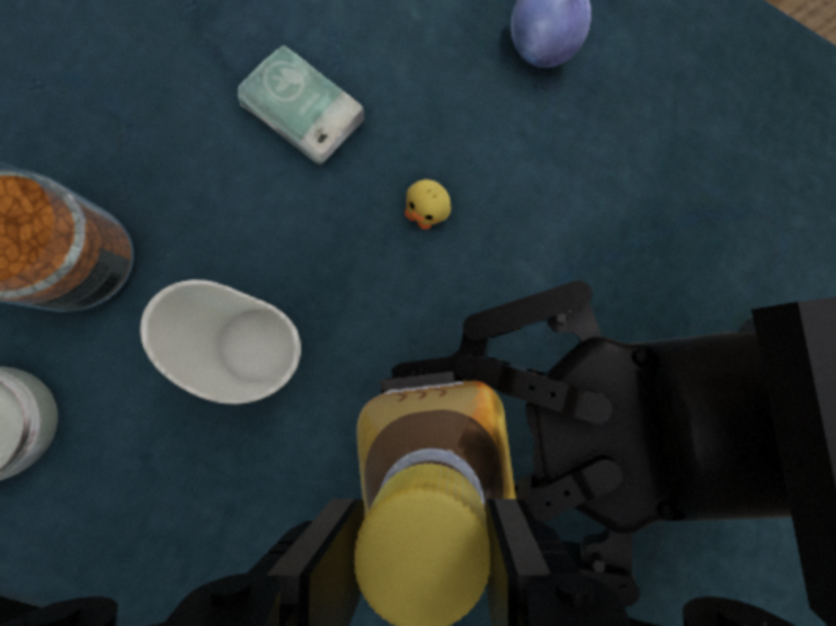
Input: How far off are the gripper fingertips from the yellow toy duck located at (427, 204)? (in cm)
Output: 25 cm
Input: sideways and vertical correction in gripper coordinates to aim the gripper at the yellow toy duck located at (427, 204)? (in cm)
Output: 1 cm to the left; 15 cm up
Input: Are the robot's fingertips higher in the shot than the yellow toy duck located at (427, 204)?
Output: no
